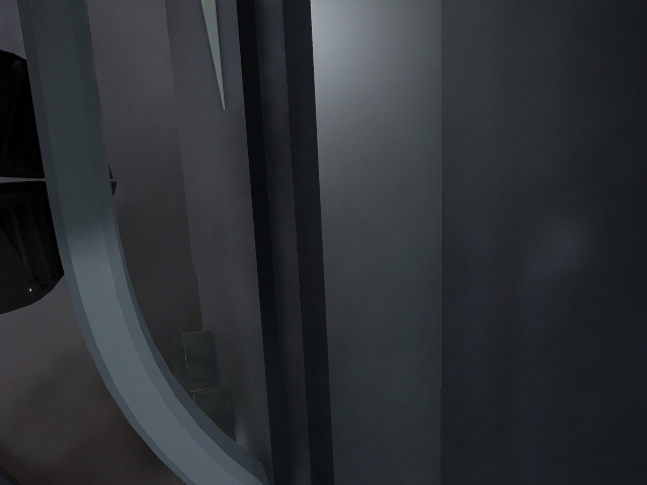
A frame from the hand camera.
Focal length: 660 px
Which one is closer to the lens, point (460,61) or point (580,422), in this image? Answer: Going with point (460,61).
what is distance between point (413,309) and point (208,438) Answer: It comes to 5.7 cm.
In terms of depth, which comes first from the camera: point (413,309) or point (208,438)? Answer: Going with point (413,309).
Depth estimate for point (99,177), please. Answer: I'd say 11.6 cm.
